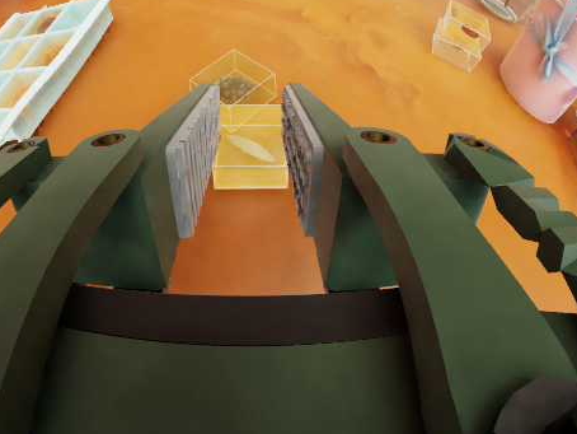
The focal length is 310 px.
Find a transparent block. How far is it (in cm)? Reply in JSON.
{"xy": [254, 130], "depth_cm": 11.5}
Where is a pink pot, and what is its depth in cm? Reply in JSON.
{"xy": [566, 21], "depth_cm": 9.1}
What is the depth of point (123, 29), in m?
0.178
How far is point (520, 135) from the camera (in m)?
0.143
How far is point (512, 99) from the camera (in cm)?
15.6
